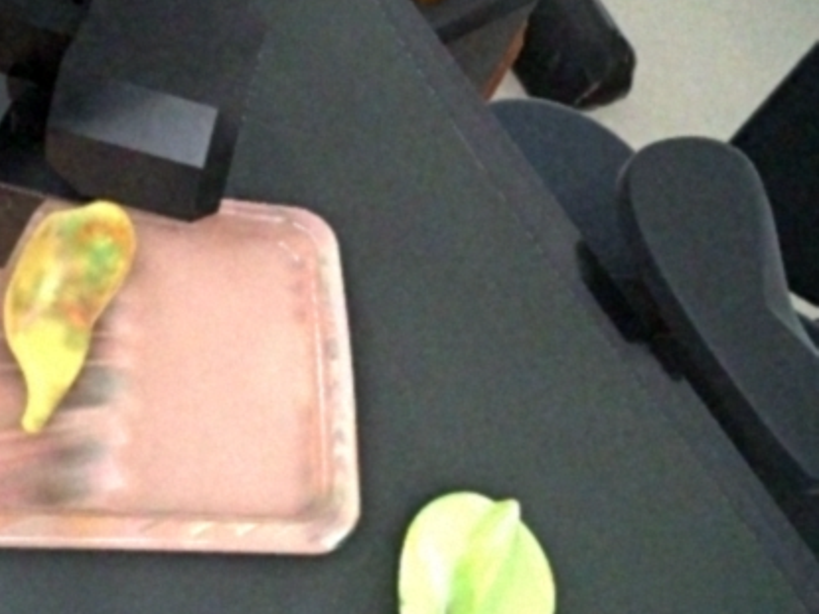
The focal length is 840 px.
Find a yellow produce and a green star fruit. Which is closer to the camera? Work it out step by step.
Yellow produce: at (48, 330), depth ≈ 29.2 cm
Green star fruit: at (494, 609), depth ≈ 26.5 cm
Compare the depths: 26.5 < 29.2
Answer: green star fruit
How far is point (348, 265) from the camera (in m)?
0.369
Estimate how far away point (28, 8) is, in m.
0.189
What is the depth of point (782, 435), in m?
0.487
